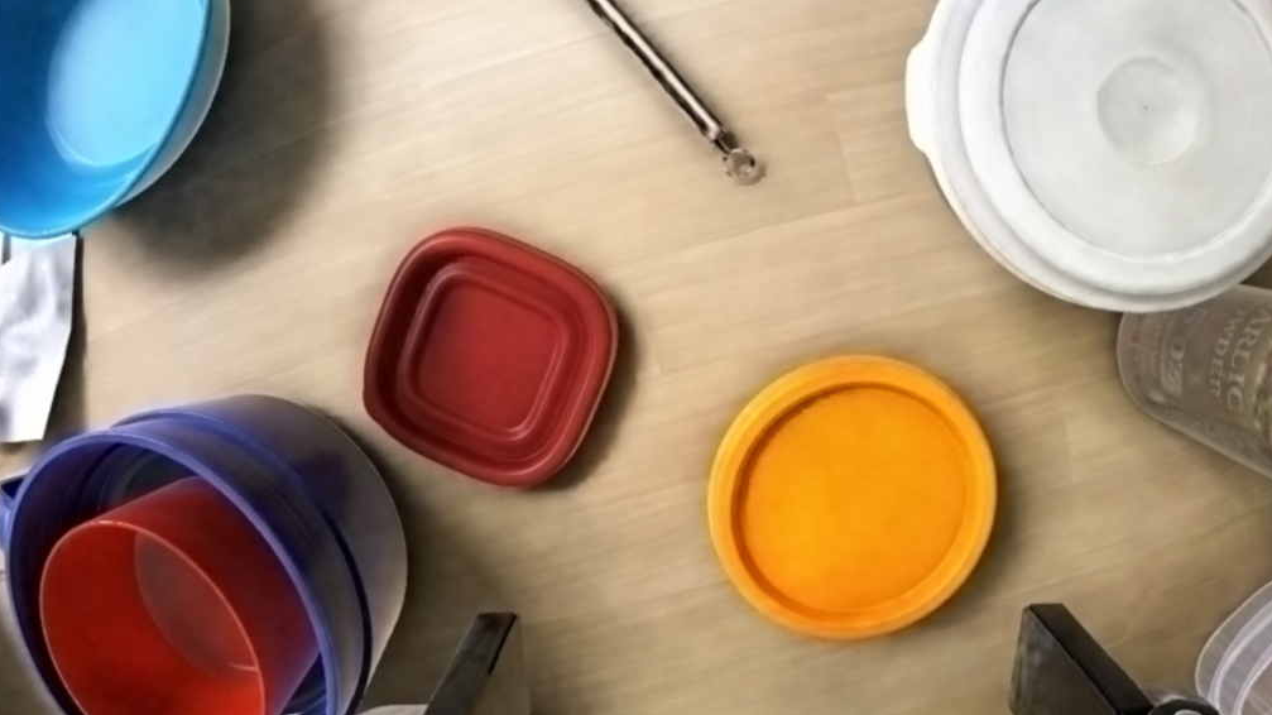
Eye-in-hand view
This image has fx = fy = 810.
- I'd like to know the width of the round orange container at <826, 446>. In millimeters, please. Leave out the unit.
= 77
- When you look at this photo, can you tell me which of the two, the white lidded container at <1093, 61> or the white sheet at <34, 330>, is positioned farther away from the camera that took it?
= white sheet
- Checking: how far is the blue bowl at <115, 43> from my camera right now in millimeters? Leave out the unit.
= 197
- Let me check the distance from the blue bowl at <115, 43> to the white sheet at <34, 330>. In millimeters, please. Leave out the unit.
= 101
